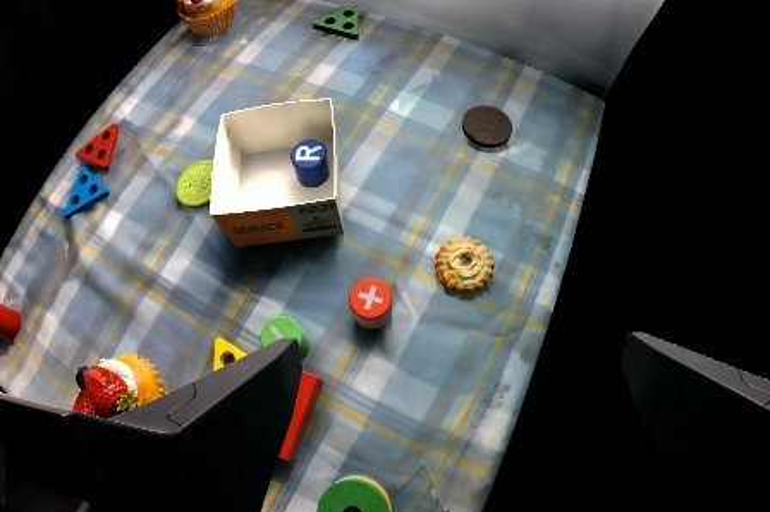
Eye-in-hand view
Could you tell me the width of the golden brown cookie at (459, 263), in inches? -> 1.7
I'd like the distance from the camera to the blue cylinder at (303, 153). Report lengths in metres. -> 0.310
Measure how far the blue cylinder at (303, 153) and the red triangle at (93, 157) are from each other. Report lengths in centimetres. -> 23.0
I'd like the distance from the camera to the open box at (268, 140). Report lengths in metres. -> 0.329
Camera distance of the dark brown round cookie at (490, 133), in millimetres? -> 363
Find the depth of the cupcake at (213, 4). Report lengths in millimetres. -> 352
